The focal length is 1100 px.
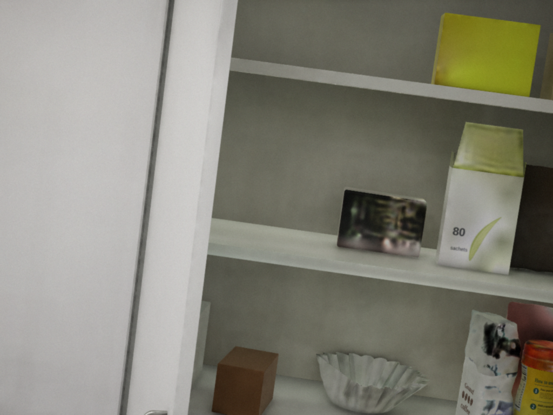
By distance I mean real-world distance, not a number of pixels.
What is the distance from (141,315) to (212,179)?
1.453ft

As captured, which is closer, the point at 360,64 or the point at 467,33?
the point at 467,33

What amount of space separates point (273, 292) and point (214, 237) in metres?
0.279

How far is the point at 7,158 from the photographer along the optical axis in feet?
5.565

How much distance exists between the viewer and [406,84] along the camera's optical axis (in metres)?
1.666

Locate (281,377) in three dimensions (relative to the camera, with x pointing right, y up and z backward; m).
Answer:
(0.008, -0.312, -2.014)

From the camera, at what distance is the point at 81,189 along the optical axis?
5.556 ft

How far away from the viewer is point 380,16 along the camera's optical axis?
1946 millimetres

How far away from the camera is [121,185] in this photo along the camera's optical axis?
168.9cm

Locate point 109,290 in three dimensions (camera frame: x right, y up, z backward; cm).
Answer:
(-26.0, -12.9, -170.7)

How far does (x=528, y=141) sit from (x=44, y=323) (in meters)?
0.895

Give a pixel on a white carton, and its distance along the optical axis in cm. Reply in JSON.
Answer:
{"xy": [480, 213], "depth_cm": 177.8}

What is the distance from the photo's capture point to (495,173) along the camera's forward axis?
1770 mm

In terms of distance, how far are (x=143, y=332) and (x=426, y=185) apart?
61.6 cm

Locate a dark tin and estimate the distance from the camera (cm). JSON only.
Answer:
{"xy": [383, 221], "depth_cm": 183.4}

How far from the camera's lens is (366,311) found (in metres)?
2.004

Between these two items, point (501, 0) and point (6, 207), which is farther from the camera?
point (501, 0)

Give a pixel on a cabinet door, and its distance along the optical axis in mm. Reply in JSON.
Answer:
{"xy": [173, 351], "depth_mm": 1376}

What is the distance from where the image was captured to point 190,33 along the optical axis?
1.483 metres

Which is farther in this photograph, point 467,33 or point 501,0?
point 501,0
